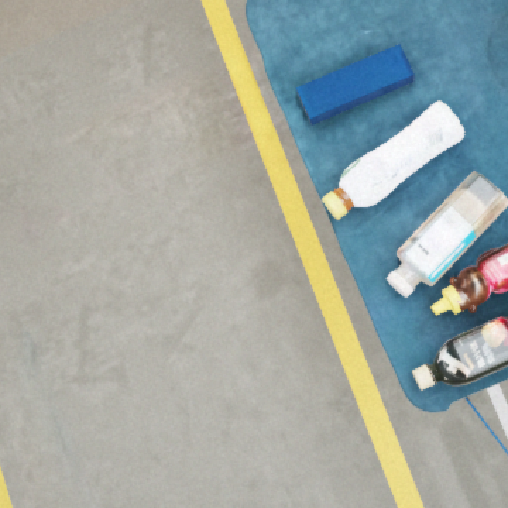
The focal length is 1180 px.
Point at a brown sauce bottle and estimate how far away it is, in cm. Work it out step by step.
Location: (505, 258)
Opposite edges: (482, 254), (506, 291)
Span in pixels = sqrt((506 - 482)**2 + (291 - 254)**2) = 44 px
Actual span ~ 6.2 cm
Distance = focal length * actual span / span in pixels = 1180 * 6.2 / 44 = 166.3 cm
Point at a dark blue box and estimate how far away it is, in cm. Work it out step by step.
Location: (387, 69)
Opposite edges: (303, 106), (408, 62)
Span in pixels = sqrt((408 - 303)**2 + (106 - 62)**2) = 114 px
Actual span ~ 16.6 cm
Distance = focal length * actual span / span in pixels = 1180 * 16.6 / 114 = 171.8 cm
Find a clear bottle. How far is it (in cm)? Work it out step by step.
Location: (467, 205)
Opposite edges: (404, 279), (493, 184)
Span in pixels = sqrt((493 - 404)**2 + (279 - 184)**2) = 130 px
Actual span ~ 18.2 cm
Distance = focal length * actual span / span in pixels = 1180 * 18.2 / 130 = 165.2 cm
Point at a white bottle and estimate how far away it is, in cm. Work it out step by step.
Location: (385, 167)
Opposite edges: (341, 200), (455, 114)
Span in pixels = sqrt((455 - 341)**2 + (200 - 114)**2) = 143 px
Actual span ~ 20.1 cm
Distance = focal length * actual span / span in pixels = 1180 * 20.1 / 143 = 165.9 cm
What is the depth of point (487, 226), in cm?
165.5
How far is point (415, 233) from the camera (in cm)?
164.5
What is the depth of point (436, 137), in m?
1.656
